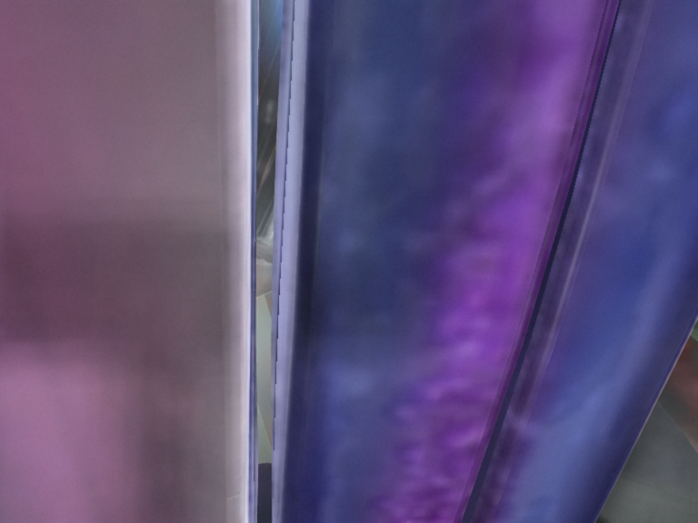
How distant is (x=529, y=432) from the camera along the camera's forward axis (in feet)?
0.202

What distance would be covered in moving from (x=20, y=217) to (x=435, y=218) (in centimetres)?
2.8

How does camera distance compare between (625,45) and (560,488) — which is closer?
(625,45)

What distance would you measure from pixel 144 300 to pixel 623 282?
3.7 cm

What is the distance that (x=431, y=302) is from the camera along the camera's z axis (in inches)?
1.97

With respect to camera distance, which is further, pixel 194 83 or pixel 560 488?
pixel 560 488

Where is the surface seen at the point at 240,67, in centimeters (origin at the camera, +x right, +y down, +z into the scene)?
(-0.6, -1.1, 3.9)

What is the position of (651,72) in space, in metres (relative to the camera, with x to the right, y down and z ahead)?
(0.021, -0.013, 0.045)

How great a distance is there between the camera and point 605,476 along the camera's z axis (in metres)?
0.067

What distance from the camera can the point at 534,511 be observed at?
69mm

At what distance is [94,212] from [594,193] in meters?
0.035

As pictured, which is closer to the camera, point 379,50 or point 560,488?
point 379,50

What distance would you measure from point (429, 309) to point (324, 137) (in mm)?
16

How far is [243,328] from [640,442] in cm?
5.9

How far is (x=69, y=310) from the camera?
0.152ft

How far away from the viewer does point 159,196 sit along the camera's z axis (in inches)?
1.65

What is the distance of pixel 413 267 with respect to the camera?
0.159 feet

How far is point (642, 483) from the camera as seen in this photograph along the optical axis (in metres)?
0.080

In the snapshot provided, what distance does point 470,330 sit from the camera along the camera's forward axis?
52 mm

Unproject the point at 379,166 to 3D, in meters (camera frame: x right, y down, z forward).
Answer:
(0.002, -0.006, 0.044)
